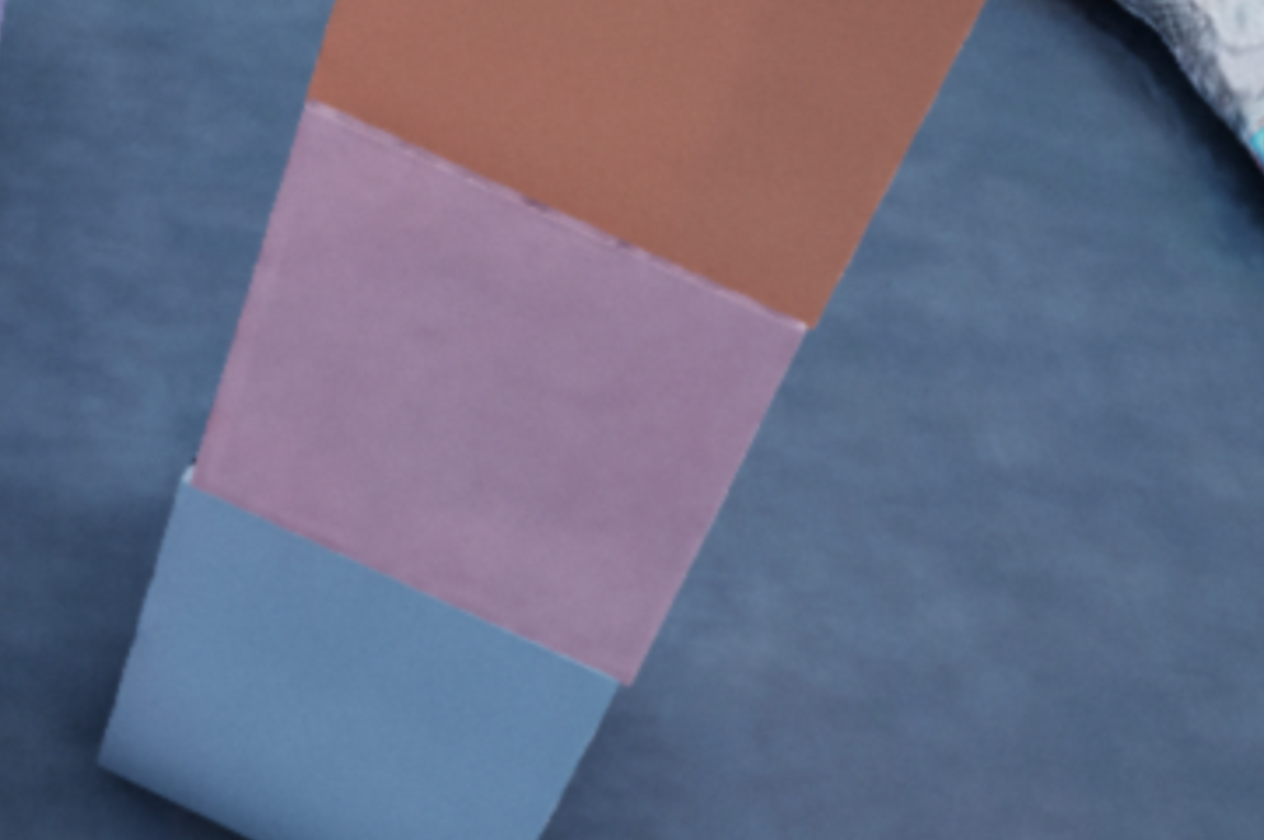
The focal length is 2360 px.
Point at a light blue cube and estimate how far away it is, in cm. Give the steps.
Pixel: (348, 771)
Endpoints: (140, 609), (549, 821)
Span in the image = √((549 − 140)² + (821 − 609)²) = 461 px
Physical span ≈ 7.0 cm
Distance from the camera = focal length × physical span / span in the image = 2360 × 7.0 / 461 = 35.8 cm
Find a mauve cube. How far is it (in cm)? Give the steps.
Pixel: (390, 400)
Endpoints: (248, 290), (720, 506)
Span in the image = √((720 − 248)² + (506 − 290)²) = 519 px
Physical span ≈ 7.0 cm
Distance from the camera = focal length × physical span / span in the image = 2360 × 7.0 / 519 = 31.8 cm
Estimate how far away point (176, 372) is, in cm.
46.0
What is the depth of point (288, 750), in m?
0.368
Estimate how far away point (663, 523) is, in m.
0.320
